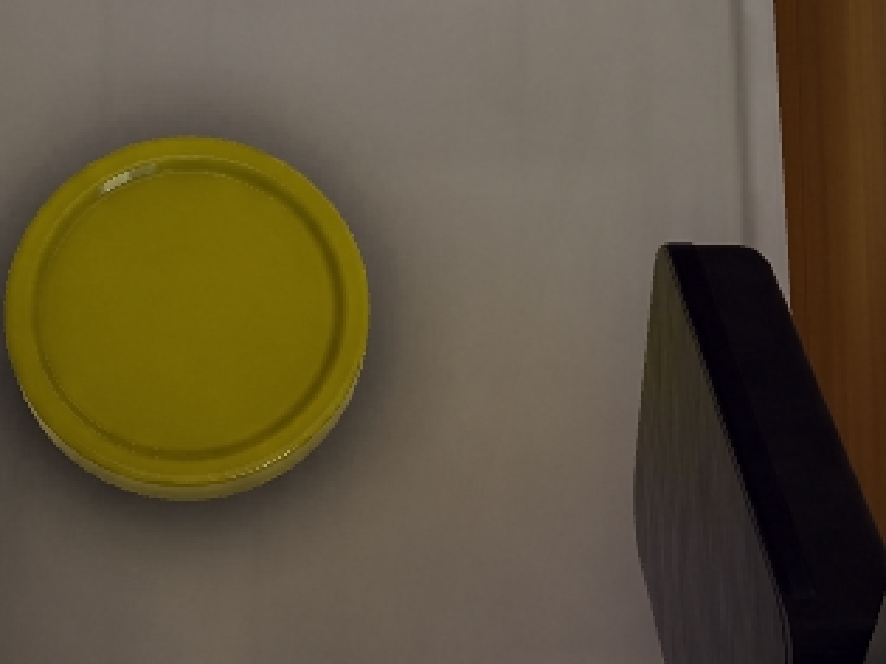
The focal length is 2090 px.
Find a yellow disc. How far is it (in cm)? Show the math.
Position in the image: (172, 367)
Opposite edges: (5, 317), (368, 317)
Apparent size = 368 - 5 = 363 px
Actual size ≈ 3.2 cm
Depth = focal length × actual size / apparent size = 2090 × 3.2 / 363 = 18.4 cm
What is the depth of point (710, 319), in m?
0.115
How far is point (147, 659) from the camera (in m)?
0.179
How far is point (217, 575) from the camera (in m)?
0.181
